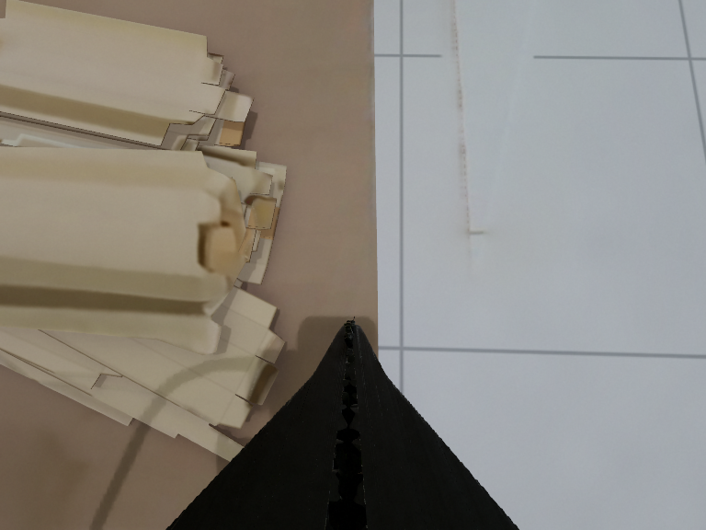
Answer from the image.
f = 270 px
| distance camera to the spot at pixel (16, 331) (mm) | 149 |
| the flat blank at (63, 387) camera distance (mm) | 154 |
| the spot at pixel (230, 362) distance from lens (mm) | 143 |
| the spot at pixel (42, 205) depth from viewpoint (mm) | 152 |
| the cardboard blank at (52, 49) observed depth (mm) | 171 |
| the spot at pixel (218, 383) z distance from camera (mm) | 141 |
